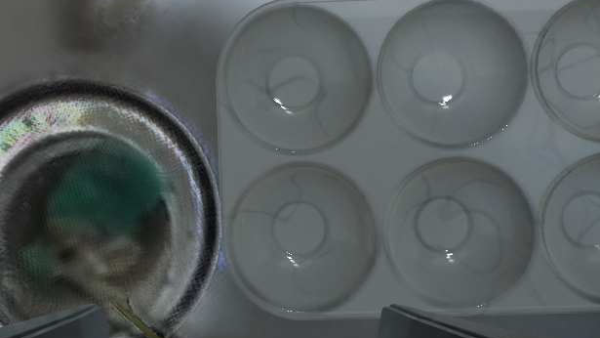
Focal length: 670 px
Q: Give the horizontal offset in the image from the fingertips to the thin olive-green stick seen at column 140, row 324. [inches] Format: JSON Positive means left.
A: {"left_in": 1.4}
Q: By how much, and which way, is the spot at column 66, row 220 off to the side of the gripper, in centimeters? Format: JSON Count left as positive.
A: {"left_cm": 6.6}
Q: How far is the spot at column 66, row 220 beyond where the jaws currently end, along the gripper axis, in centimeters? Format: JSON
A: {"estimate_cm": 11.9}
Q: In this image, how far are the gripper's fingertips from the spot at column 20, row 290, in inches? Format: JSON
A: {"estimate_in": 6.1}
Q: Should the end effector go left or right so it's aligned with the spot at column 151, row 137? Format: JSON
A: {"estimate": "left"}
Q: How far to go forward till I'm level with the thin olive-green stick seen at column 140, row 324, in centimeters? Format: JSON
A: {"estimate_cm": 8.2}
